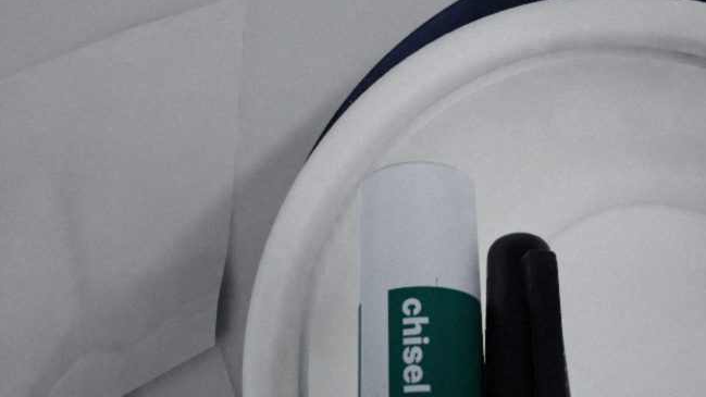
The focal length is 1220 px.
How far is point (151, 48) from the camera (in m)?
0.419
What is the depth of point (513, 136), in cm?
27.6
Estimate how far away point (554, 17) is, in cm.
24.0
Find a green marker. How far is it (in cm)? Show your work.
Pixel: (431, 242)
Edge pixels: (357, 278), (479, 278)
Span in the image = 479 - 357 = 122 px
Actual span ≈ 1.7 cm
Depth = focal length * actual span / span in the image = 1220 * 1.7 / 122 = 17.0 cm
